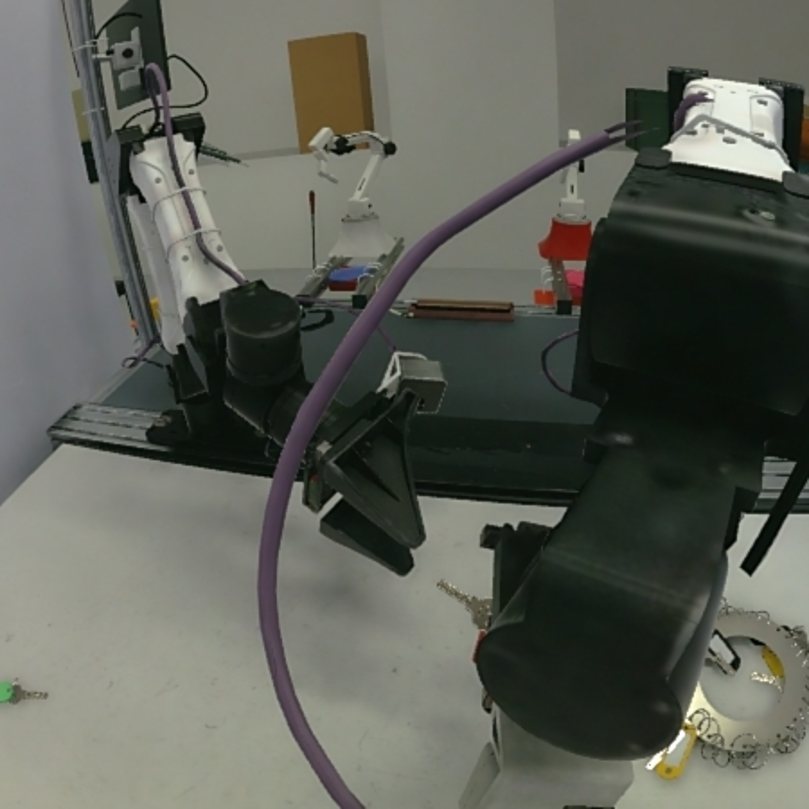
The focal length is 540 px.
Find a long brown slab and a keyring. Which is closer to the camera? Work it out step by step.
Long brown slab: pixel (421, 306), depth ≈ 101.3 cm
Keyring: pixel (784, 658), depth ≈ 31.8 cm
Compare the depths: 31.8 < 101.3
Answer: keyring
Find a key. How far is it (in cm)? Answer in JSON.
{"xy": [6, 696], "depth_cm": 36.6}
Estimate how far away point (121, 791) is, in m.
0.305
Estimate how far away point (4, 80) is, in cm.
60.4
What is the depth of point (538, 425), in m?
0.681
